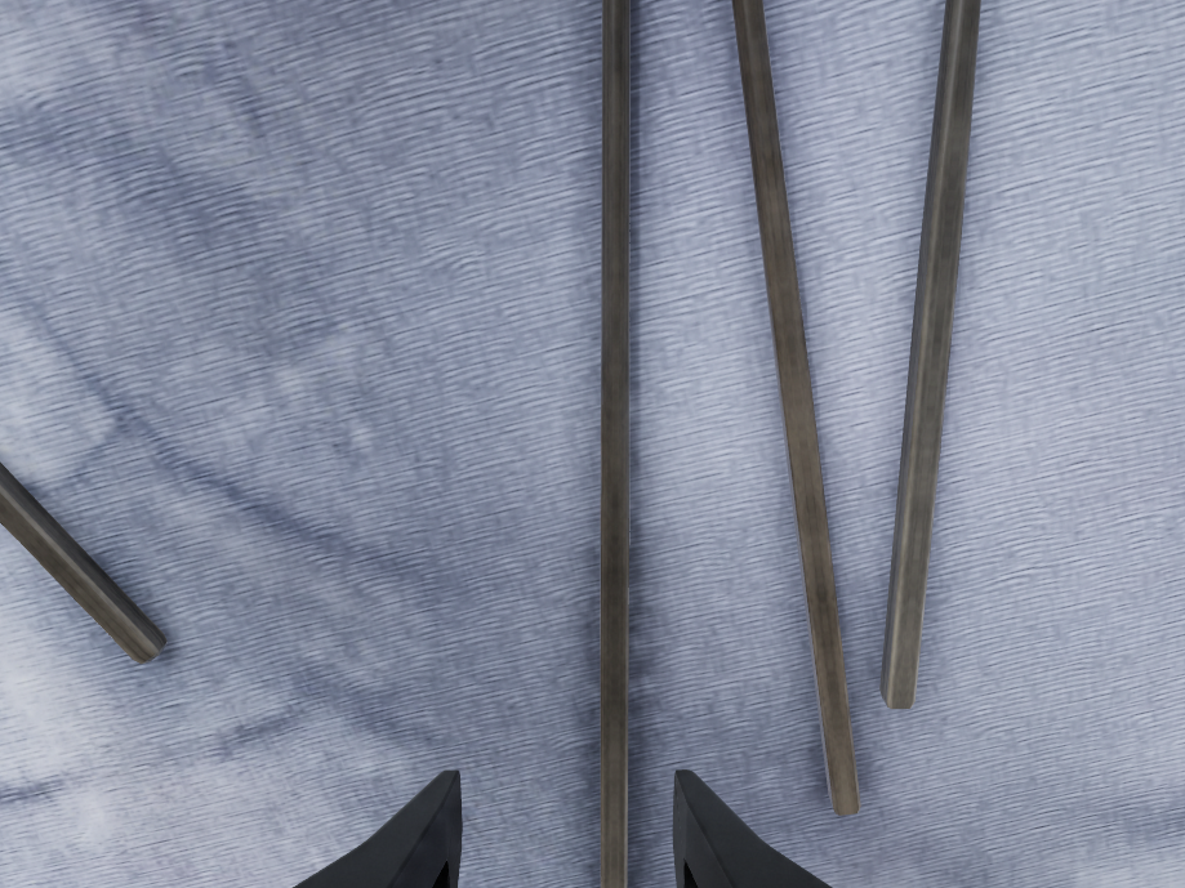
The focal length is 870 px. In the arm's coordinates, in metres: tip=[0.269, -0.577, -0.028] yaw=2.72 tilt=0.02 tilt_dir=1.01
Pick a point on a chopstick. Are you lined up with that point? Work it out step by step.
Chopstick: at (749, 47)
Where the gripper would land: (570, 658)
Offset right in the picture ≈ 0.032 m
Offset up in the picture ≈ 0.123 m
Picture right, in the arm's axes = (cos(yaw), sin(yaw)) = (cos(2.72), sin(2.72)) = (-0.912, 0.409)
Picture up, in the arm's axes = (-sin(yaw), cos(yaw)) = (-0.409, -0.912)
Move = offset right × picture right + offset up × picture up = 0.032 × (-0.912, 0.409) + 0.123 × (-0.409, -0.912) = (-0.079, -0.099) m
Goal = tip + move = (0.269, -0.577) + (-0.079, -0.099) = (0.190, -0.676) m
Distance to move = √((-0.079)² + (-0.099)²) = 0.127 m
Lined up (within 0.02 m)? 0.127 ≥ 0.02, so no
